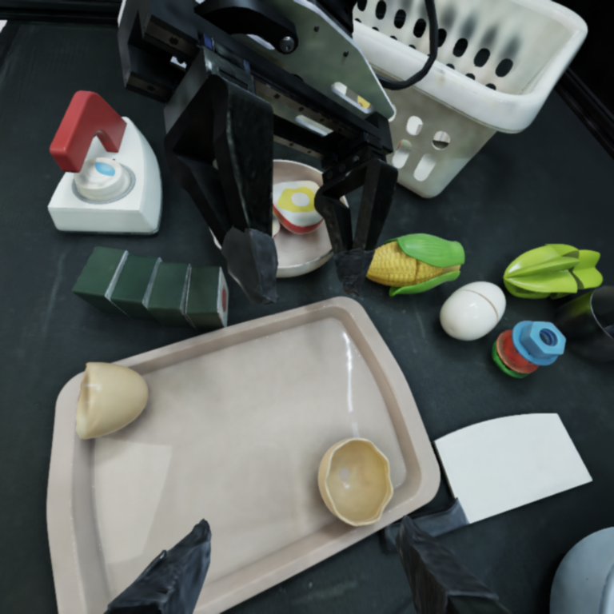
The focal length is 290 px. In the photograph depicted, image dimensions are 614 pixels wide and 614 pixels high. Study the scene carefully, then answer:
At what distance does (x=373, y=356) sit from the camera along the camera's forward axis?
0.706 feet

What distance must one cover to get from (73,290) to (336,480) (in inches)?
8.19

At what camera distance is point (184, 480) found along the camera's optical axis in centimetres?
17.7

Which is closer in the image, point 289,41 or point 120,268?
point 289,41

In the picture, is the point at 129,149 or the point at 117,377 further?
the point at 129,149

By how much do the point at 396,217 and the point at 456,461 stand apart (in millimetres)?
217

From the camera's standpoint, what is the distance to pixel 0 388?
7.55 inches

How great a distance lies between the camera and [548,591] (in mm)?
176

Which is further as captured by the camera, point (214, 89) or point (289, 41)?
point (289, 41)

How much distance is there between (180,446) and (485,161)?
423 mm

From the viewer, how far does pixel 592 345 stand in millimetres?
231

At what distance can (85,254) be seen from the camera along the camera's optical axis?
239 mm

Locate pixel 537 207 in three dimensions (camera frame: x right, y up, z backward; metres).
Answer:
(0.253, 0.109, -0.319)

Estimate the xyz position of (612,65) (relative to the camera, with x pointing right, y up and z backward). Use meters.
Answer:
(0.402, 0.318, -0.381)

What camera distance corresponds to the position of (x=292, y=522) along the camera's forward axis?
17.5 centimetres

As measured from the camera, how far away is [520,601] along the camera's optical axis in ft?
0.566

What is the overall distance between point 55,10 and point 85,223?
1.197 feet
